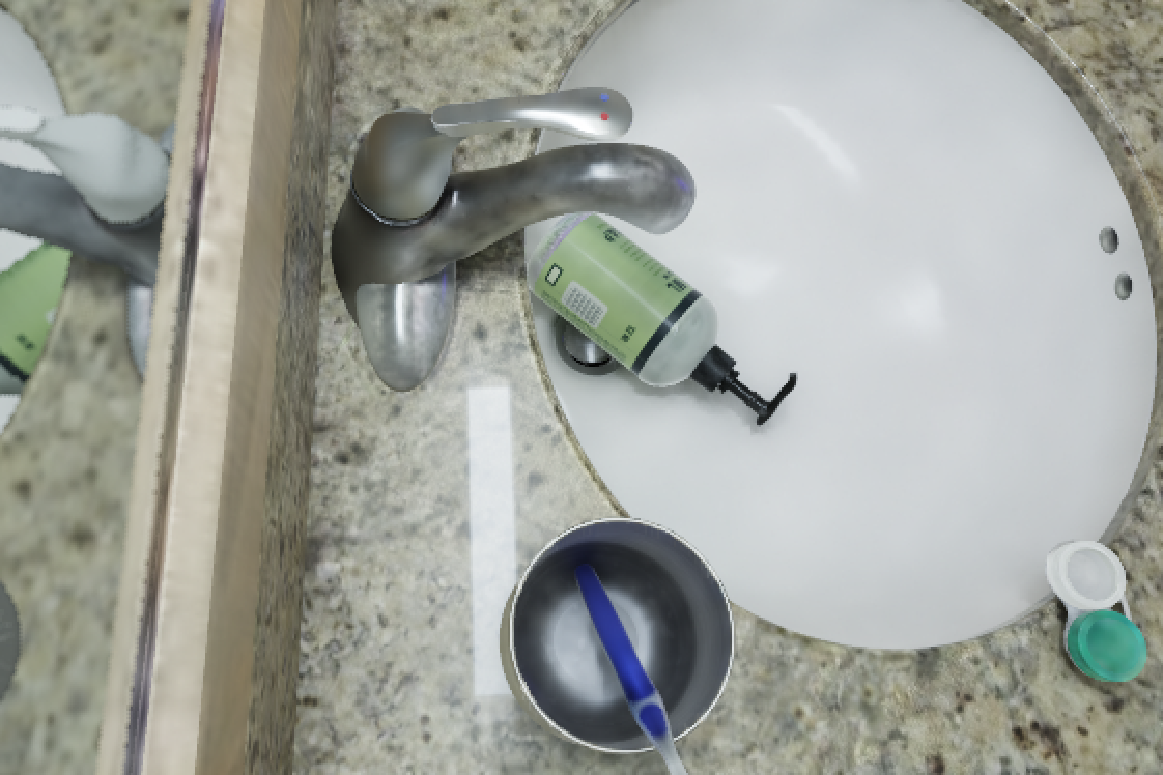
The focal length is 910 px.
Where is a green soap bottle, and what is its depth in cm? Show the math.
Position in the image: (587, 268)
Opposite edges: (545, 235), (701, 360)
Size in the image = √((701 - 545)² + (360 - 235)²) = 200 px
Physical size ≈ 12.6 cm
Depth = focal length × physical size / size in the image = 910 × 12.6 / 200 = 57.3 cm
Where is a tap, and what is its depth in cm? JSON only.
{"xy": [399, 291], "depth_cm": 45.0}
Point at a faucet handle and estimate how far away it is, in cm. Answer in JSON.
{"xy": [411, 164], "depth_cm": 39.2}
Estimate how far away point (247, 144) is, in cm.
34.5
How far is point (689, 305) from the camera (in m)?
0.564
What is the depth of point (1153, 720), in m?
0.413
